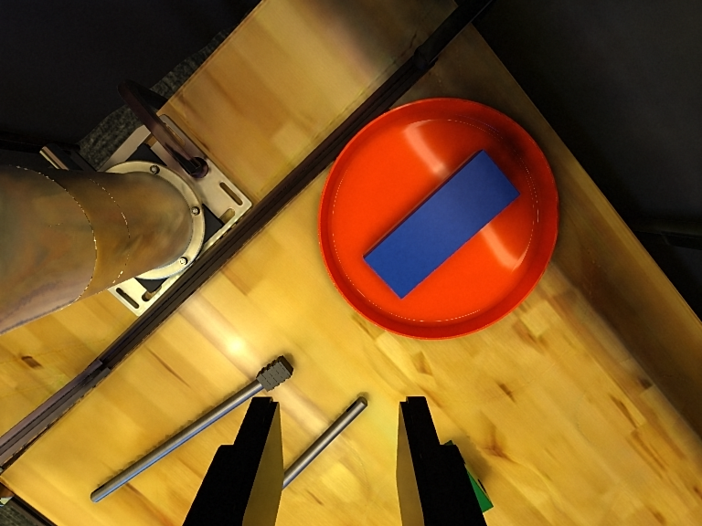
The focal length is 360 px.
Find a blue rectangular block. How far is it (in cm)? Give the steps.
Location: (418, 232)
Endpoints: (380, 276), (500, 169)
Span in pixels = sqrt((500 - 380)^2 + (276 - 169)^2) = 161 px
True span: about 15.9 cm
Distance = focal length * true span / span in pixels = 360 * 15.9 / 161 = 35.6 cm
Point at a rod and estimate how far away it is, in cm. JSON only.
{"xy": [332, 434], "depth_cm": 42.7}
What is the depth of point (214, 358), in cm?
42.3
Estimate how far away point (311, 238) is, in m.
0.398
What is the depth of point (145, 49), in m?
0.917
